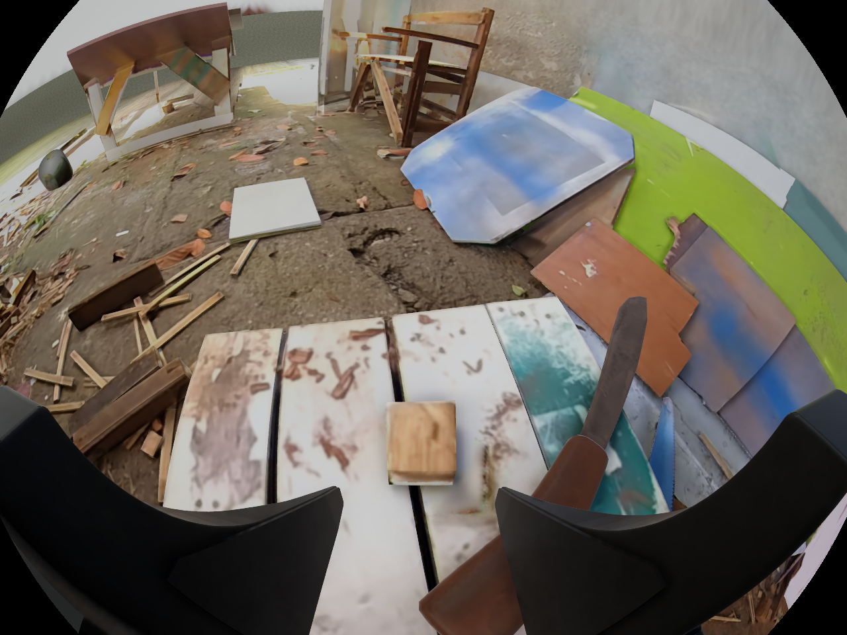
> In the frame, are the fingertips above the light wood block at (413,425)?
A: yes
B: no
B: no
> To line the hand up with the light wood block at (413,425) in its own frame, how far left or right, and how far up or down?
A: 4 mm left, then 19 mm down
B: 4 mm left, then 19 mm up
A: 4 mm left, then 19 mm down
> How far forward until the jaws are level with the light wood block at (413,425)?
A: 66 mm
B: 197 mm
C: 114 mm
A: 66 mm
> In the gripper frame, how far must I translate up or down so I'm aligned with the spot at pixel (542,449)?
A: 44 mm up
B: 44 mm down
B: 44 mm down
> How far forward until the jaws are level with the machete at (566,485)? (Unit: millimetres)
24 mm
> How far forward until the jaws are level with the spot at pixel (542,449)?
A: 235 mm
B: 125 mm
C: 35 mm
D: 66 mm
D: 66 mm
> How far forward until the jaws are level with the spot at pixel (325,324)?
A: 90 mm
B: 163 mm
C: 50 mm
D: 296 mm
B: 163 mm
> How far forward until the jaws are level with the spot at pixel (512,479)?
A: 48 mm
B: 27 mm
A: 48 mm
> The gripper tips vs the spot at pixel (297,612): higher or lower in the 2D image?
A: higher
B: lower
A: higher
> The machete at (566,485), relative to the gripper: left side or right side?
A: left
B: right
B: right
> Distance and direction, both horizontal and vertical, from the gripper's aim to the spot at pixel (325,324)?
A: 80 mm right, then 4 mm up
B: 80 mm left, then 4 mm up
B: 80 mm left, then 4 mm up
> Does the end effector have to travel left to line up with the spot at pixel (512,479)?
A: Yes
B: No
B: No
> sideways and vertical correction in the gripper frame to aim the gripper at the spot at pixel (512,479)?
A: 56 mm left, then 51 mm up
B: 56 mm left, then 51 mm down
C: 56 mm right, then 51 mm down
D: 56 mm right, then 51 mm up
C: 56 mm right, then 51 mm down
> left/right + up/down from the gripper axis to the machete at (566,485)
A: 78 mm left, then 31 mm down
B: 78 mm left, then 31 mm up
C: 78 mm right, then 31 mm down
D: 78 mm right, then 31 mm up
C: 78 mm right, then 31 mm down
